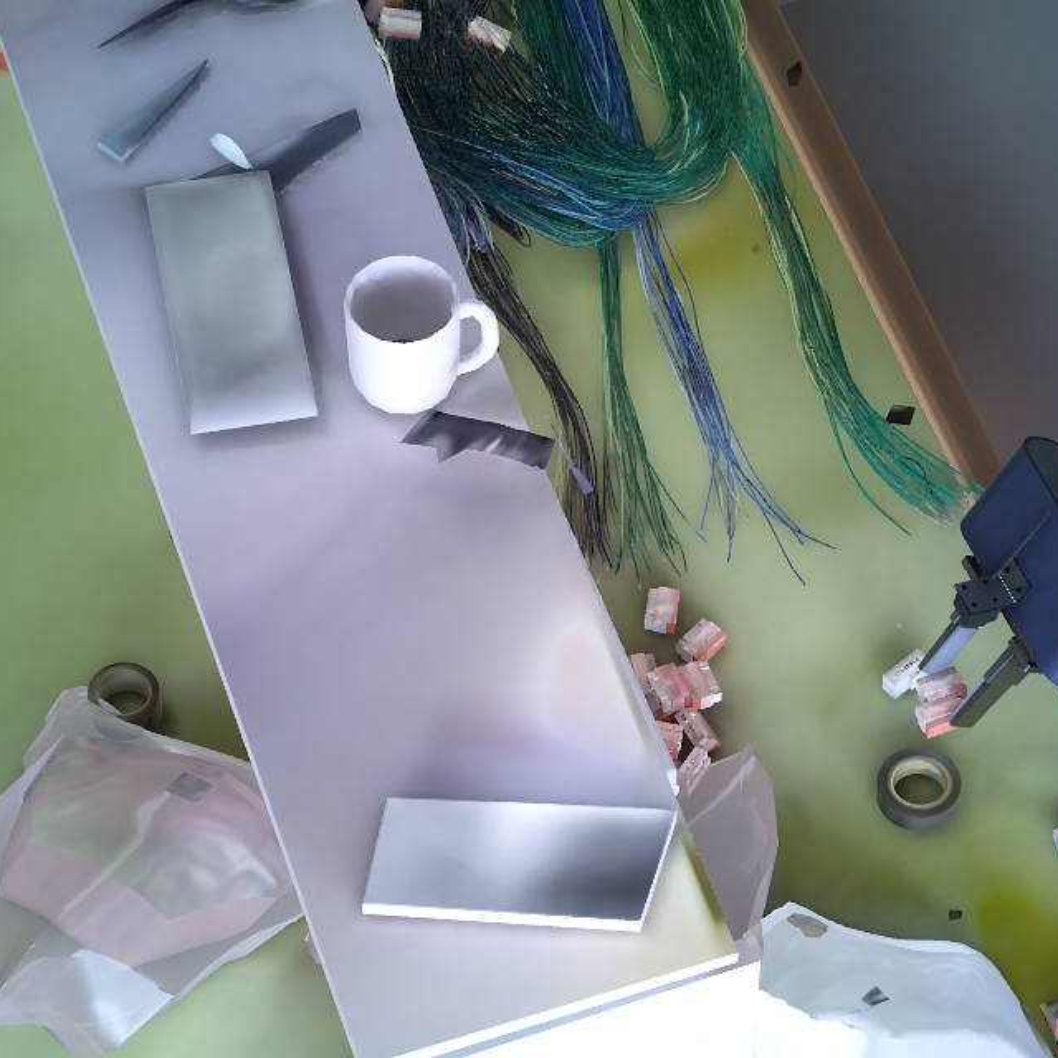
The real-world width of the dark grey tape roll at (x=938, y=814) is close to 0.06 meters.
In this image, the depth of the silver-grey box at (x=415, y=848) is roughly 3.59 meters.
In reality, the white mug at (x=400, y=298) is 0.09 meters wide.
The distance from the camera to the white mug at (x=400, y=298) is 3.80 meters.
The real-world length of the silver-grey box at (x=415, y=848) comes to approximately 0.18 meters.
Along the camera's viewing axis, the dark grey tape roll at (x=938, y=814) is 4.02 meters out.
